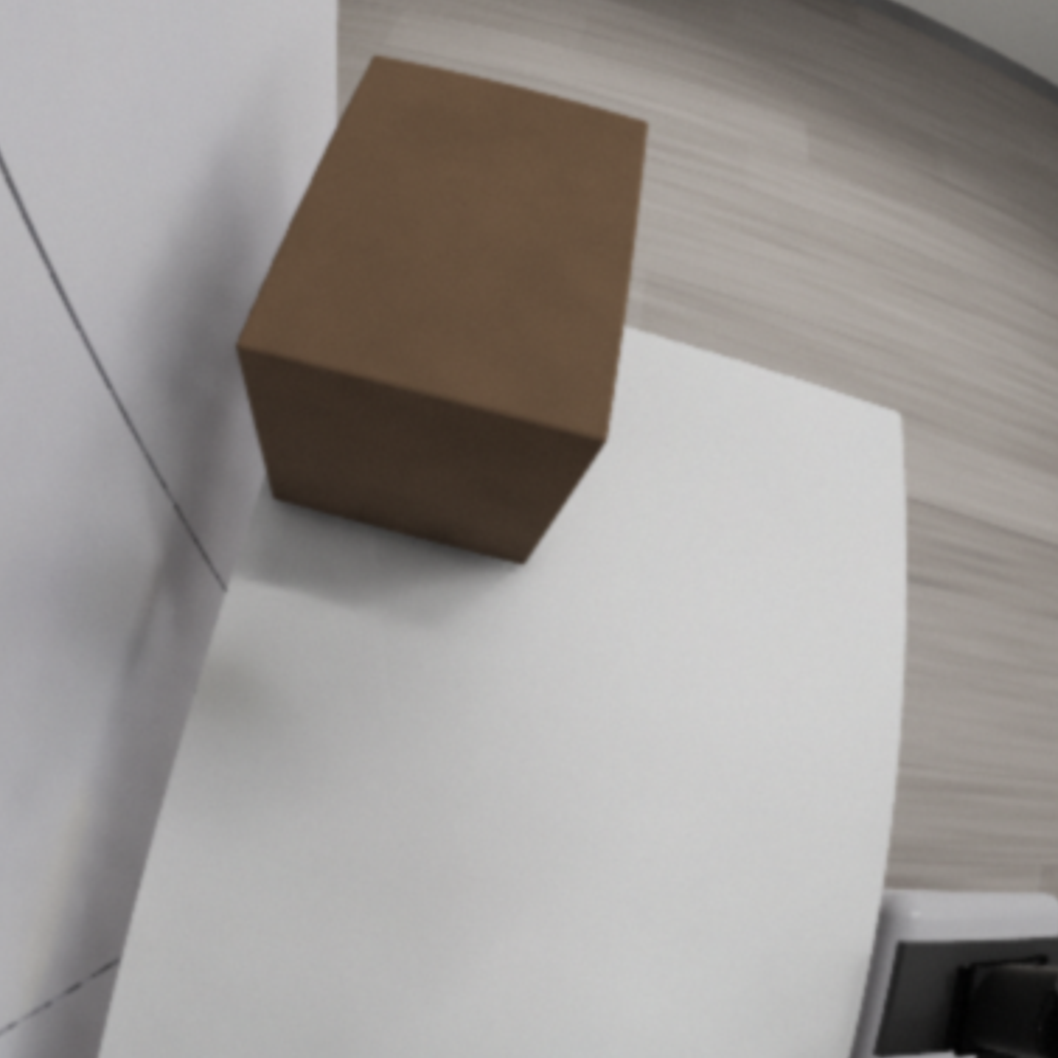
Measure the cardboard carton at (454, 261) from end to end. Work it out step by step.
Actual size ≈ 32.9 cm
Opposite edges: (385, 530), (502, 81)
Apparent size = √((502 - 385)² + (530 - 81)²) = 464 px
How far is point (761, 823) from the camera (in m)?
0.530
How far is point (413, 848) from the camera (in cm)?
50.6
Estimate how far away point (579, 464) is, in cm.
43.1
